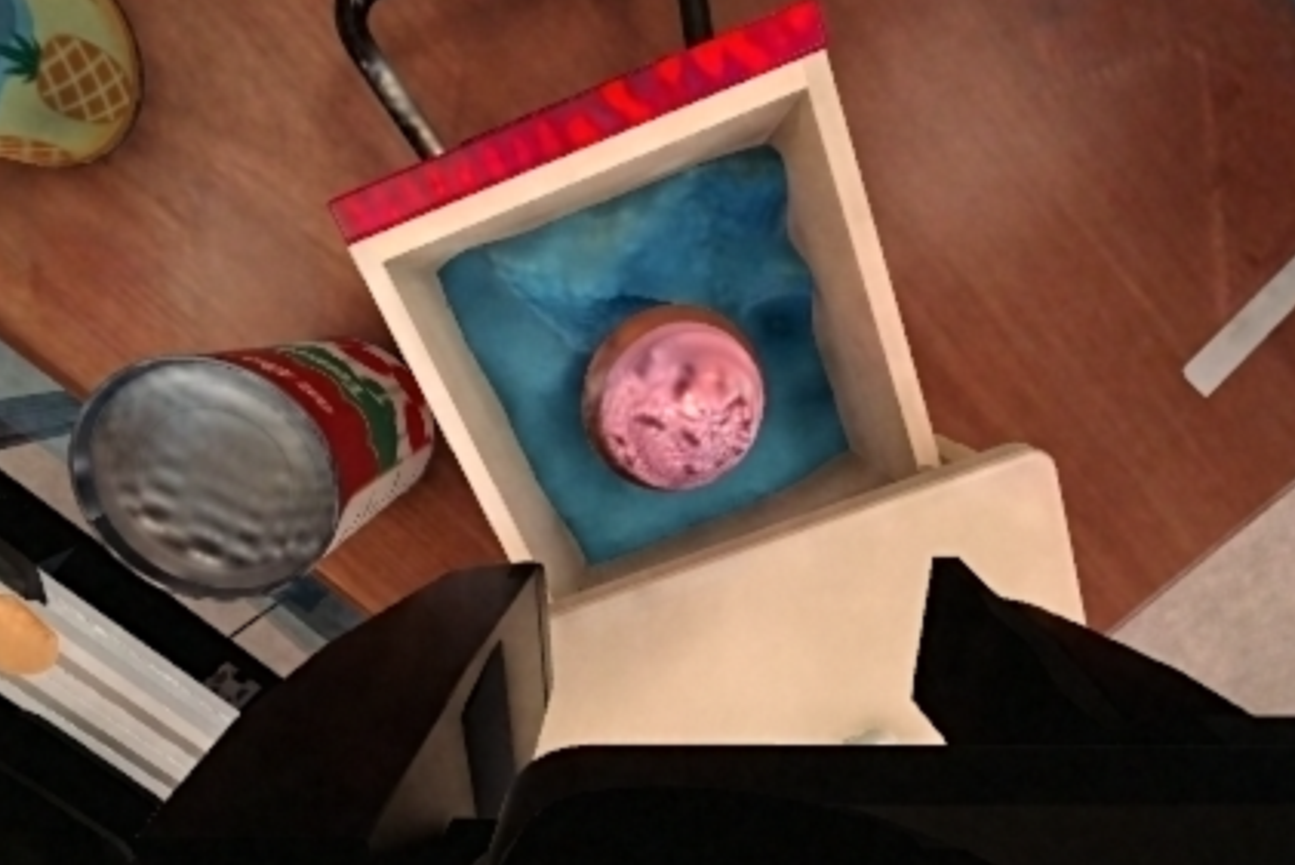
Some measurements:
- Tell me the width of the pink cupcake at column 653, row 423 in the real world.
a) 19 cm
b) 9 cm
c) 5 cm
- c)
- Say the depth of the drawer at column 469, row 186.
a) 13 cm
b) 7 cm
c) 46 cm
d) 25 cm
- a)
